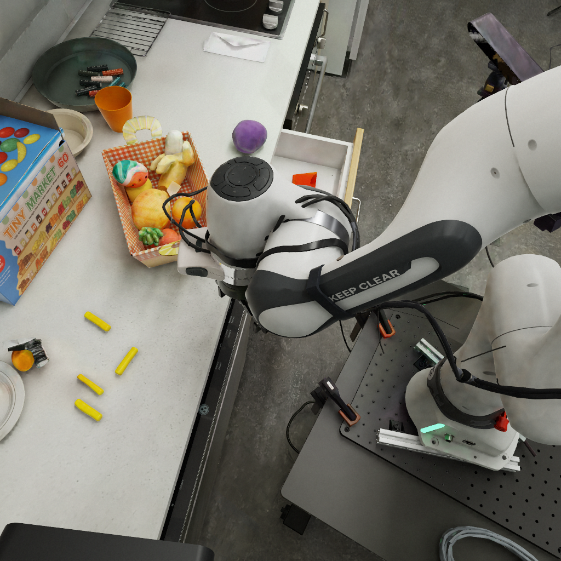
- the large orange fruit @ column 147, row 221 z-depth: 862 mm
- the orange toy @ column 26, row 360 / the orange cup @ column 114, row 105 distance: 620 mm
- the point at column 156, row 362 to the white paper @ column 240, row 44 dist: 896 mm
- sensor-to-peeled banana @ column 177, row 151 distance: 921 mm
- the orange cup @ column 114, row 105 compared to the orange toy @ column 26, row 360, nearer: the orange toy
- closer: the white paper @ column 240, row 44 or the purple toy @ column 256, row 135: the purple toy
